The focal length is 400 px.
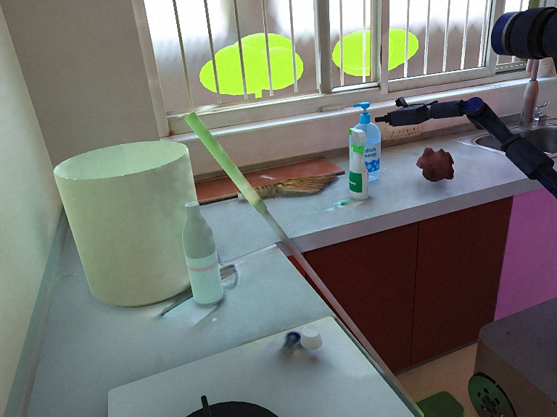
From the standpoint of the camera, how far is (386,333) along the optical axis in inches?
55.70

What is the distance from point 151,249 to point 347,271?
644 millimetres

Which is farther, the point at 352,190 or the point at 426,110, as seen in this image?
the point at 352,190

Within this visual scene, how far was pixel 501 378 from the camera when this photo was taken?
1255mm

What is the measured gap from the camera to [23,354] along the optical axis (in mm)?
717

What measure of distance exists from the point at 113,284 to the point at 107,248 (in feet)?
0.28

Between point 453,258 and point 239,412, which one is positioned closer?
point 239,412

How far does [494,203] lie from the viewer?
1.39m

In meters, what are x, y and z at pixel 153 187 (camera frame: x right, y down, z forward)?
(-0.242, -0.041, 0.785)

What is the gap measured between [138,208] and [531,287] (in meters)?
1.59

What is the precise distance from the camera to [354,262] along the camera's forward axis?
124.5 cm

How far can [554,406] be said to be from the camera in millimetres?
1090

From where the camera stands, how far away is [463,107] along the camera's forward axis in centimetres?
114.5

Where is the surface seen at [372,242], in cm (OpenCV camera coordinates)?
(28.8, 10.4, 124.4)

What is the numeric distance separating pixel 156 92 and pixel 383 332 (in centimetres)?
119.6

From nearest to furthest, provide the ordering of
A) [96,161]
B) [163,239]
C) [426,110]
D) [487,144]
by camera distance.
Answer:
[163,239] → [96,161] → [426,110] → [487,144]

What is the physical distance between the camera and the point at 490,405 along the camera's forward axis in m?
1.32

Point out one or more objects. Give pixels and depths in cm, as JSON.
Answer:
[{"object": "spray bottle", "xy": [357, 187], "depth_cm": 128.3}, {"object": "pale bucket", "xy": [138, 186], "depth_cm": 76.8}, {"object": "window sash", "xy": [441, 79], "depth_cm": 196.5}, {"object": "small straw broom", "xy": [302, 188], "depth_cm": 138.8}, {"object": "green mop", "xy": [450, 405], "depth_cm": 142.3}, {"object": "metal tap", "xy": [534, 93], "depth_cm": 183.1}]
